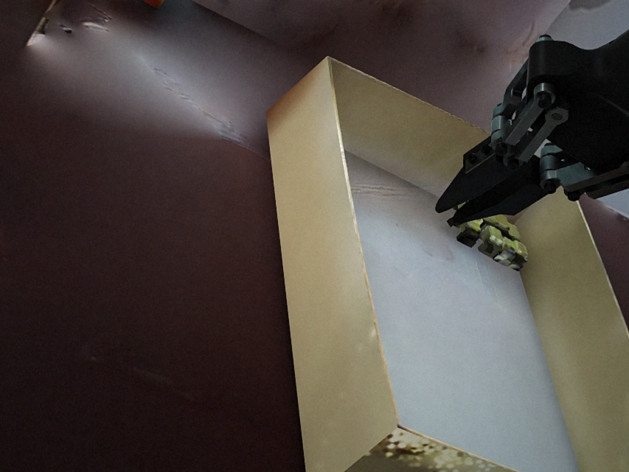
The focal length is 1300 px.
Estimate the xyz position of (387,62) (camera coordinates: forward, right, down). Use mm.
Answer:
(790, 44, -105)

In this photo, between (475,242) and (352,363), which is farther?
(475,242)

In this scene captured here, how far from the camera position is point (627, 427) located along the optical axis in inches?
23.88

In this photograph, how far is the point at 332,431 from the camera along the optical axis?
51.2 centimetres

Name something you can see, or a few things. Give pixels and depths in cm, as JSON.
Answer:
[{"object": "electronic component", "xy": [495, 237], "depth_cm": 71.3}]

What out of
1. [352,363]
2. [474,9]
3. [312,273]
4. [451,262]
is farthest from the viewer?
[474,9]

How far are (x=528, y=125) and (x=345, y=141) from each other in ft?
0.390

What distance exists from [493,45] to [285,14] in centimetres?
12.8

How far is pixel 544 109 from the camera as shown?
62.0cm

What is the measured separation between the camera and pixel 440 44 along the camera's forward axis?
783 mm

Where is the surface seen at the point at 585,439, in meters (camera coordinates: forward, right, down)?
(0.627, 0.131, 0.098)

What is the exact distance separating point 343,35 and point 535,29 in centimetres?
11.5

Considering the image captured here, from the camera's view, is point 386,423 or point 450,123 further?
point 450,123

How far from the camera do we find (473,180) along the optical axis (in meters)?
0.668

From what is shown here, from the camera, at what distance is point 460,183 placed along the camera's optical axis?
2.244 feet

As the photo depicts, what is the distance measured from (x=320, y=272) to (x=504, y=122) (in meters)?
0.139

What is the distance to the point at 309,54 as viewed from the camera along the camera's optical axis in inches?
30.81

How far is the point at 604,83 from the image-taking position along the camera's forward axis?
601mm
